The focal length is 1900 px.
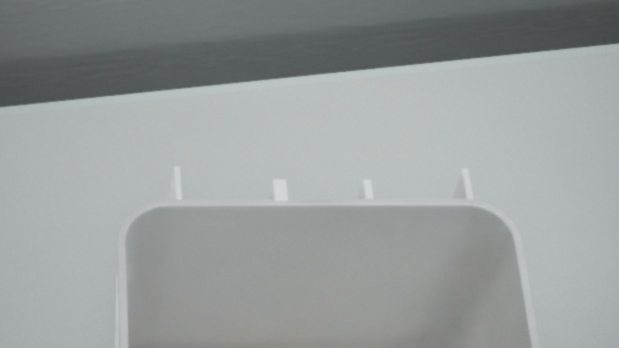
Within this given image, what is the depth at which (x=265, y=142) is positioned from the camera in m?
0.57

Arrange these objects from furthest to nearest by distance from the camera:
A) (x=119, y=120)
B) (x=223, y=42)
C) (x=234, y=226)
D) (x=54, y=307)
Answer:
1. (x=223, y=42)
2. (x=119, y=120)
3. (x=54, y=307)
4. (x=234, y=226)

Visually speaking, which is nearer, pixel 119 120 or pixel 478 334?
pixel 478 334

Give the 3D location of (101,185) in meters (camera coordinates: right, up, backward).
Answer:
(-0.061, -0.003, -0.554)

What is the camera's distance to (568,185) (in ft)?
1.90

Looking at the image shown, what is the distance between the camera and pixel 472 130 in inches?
23.05

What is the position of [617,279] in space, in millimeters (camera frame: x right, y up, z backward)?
(91, -31, -559)

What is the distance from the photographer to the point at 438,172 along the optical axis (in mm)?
574

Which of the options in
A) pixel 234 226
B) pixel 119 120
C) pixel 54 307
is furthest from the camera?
pixel 119 120

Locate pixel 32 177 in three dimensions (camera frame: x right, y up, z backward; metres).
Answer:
(-0.081, -0.001, -0.553)

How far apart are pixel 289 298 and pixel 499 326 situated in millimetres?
53

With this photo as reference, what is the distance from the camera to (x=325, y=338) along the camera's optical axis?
0.48 metres

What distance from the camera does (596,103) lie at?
59.9 centimetres

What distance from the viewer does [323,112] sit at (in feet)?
1.91

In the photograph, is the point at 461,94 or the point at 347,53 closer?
the point at 461,94

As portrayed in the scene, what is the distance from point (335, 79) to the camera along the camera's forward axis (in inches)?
23.24

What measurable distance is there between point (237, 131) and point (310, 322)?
0.12 m

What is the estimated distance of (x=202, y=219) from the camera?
1.425 feet

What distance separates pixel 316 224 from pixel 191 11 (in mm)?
231

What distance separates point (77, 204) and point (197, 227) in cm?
12.0

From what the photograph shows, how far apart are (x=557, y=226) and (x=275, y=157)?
0.286ft

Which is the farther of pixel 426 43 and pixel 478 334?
pixel 426 43

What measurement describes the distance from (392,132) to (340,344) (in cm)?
11.6
